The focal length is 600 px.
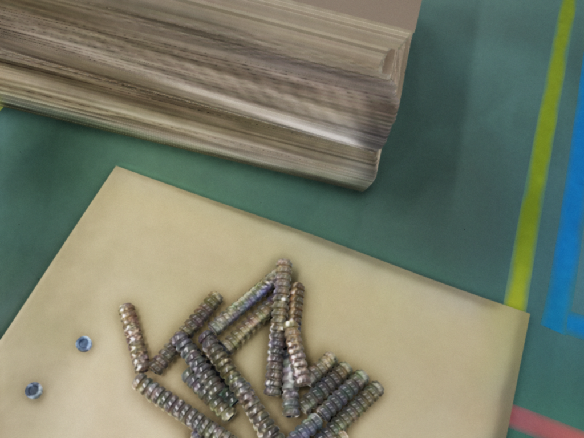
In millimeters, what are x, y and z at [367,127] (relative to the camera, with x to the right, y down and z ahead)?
(49, -60, 387)

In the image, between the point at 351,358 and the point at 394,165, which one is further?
the point at 394,165

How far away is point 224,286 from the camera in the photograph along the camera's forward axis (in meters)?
0.440

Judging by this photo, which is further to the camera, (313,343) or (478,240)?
(478,240)

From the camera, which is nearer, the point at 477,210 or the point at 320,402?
the point at 320,402

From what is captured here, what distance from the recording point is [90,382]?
0.395 m

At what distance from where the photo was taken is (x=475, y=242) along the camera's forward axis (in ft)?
1.586

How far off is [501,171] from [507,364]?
17.8cm

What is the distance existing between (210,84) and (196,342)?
0.177 metres

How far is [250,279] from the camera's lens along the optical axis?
1.460 ft

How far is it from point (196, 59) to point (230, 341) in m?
0.190

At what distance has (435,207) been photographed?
0.498 metres

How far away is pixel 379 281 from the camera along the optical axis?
454 millimetres

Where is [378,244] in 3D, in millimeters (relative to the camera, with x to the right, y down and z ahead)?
(69, 20, 474)

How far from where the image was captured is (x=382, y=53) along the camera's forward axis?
32.5 cm

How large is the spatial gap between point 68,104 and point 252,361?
0.259 metres

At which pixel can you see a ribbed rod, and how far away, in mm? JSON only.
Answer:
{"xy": [321, 365], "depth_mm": 405}

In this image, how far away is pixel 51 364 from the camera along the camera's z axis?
399mm
